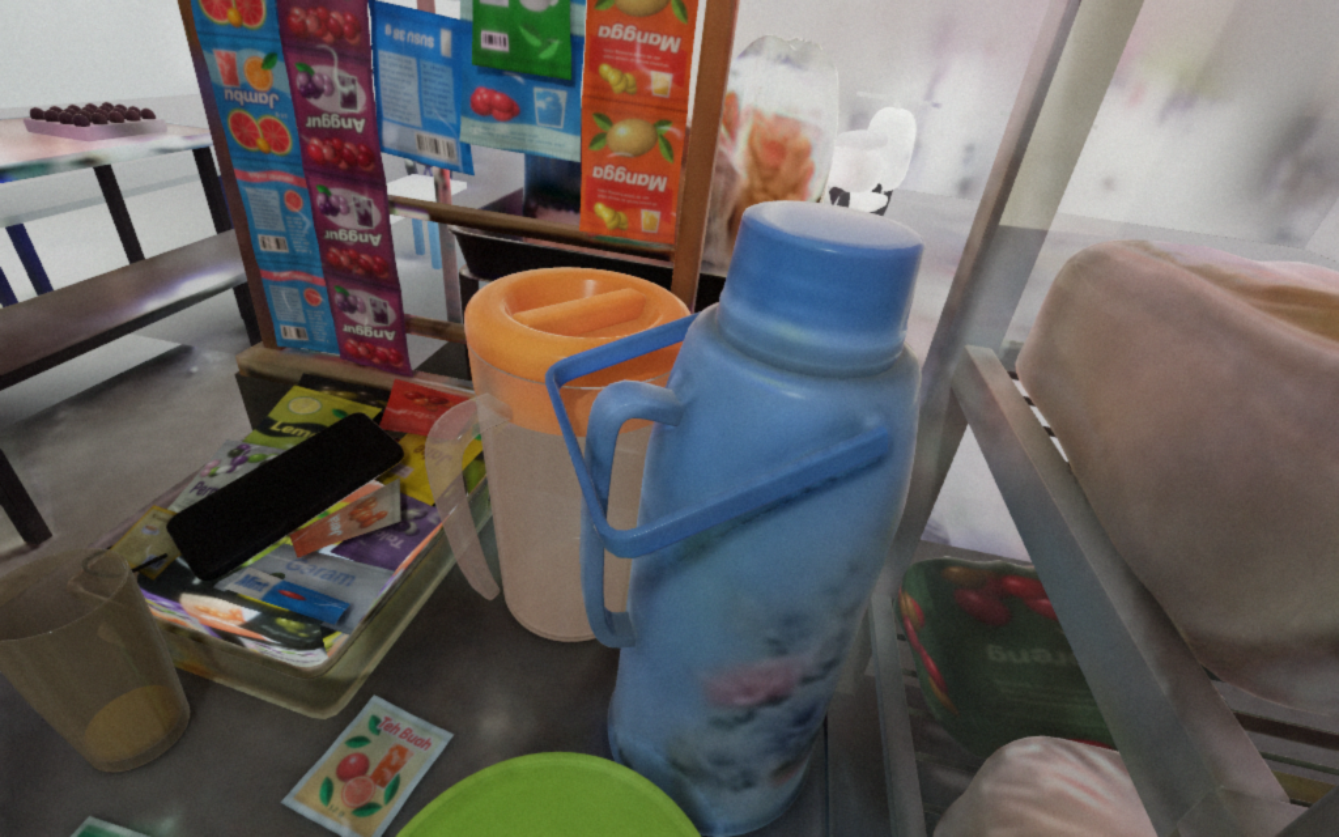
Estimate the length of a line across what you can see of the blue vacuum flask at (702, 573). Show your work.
Actual size ≈ 15.1 cm
Edges: (581, 594), (893, 540)
Size in pixels = √((893 - 581)² + (594 - 540)²) = 317 px
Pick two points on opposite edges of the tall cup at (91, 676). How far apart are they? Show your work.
Actual size ≈ 14.0 cm
Edges: (37, 559), (134, 767)
Size in pixels = √((134 - 37)² + (767 - 559)²) = 230 px
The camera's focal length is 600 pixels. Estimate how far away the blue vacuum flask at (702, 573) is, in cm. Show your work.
Depth = focal length · actual size / size in pixels = 600 · 15.1 / 317 = 28.6 cm
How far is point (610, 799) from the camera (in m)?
0.257
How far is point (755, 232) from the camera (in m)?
0.228
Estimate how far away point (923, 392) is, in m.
0.333
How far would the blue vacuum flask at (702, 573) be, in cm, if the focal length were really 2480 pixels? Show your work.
Depth = focal length · actual size / size in pixels = 2480 · 15.1 / 317 = 118.1 cm
